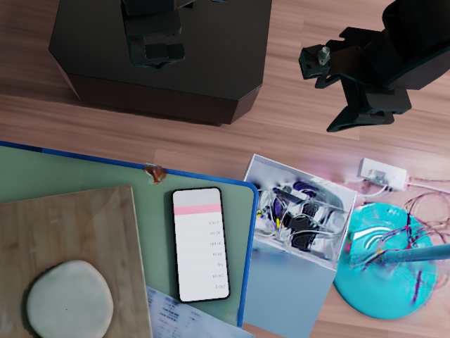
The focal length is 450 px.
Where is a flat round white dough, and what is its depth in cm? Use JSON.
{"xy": [52, 308], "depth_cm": 59.0}
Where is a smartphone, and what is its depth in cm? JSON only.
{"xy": [202, 238], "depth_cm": 65.0}
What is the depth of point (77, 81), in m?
1.275
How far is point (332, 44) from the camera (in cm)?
52.9
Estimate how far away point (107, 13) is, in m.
1.283
